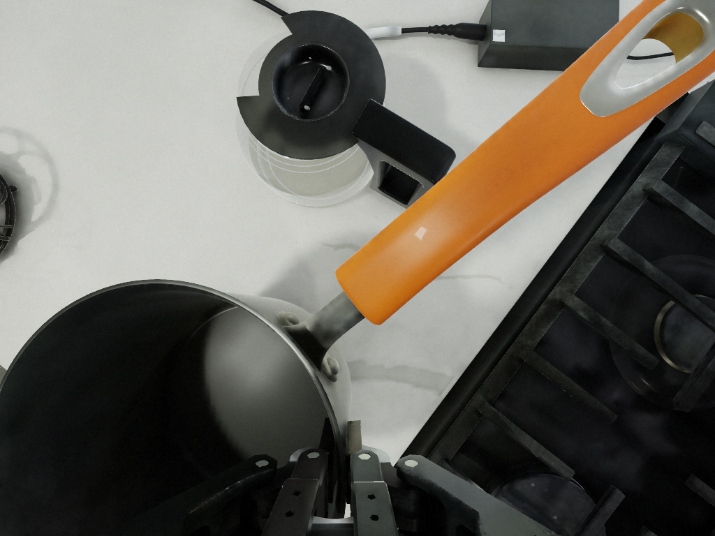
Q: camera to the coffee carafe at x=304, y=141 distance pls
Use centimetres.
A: 20.7 centimeters.
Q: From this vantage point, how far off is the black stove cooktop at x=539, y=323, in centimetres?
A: 28.5 centimeters.
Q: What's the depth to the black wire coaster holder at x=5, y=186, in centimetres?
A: 30.1 centimeters.
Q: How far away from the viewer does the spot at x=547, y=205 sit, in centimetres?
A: 30.9 centimeters.
